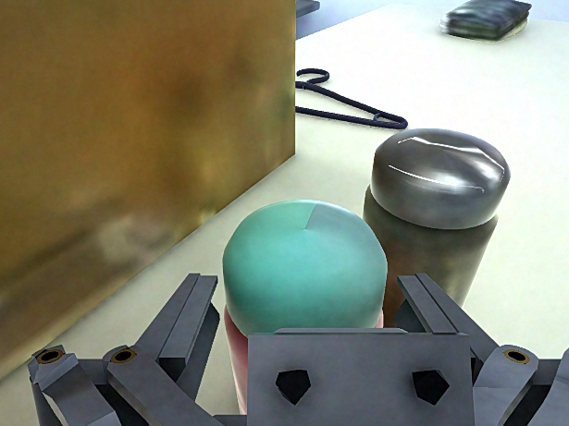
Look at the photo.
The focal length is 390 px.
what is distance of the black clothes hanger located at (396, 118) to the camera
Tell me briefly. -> 59.3 cm, roughly.
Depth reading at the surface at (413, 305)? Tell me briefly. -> 14.5 cm, roughly.
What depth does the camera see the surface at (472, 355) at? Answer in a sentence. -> The camera is 11.4 cm from the surface at (472, 355).
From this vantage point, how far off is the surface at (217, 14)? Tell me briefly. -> About 32.9 cm from the camera.
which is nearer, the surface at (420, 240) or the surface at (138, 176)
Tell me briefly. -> Closer: the surface at (420, 240)
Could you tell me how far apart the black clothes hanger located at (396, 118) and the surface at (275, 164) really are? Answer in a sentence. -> I get 22.3 cm.
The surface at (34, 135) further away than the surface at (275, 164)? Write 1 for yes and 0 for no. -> 0
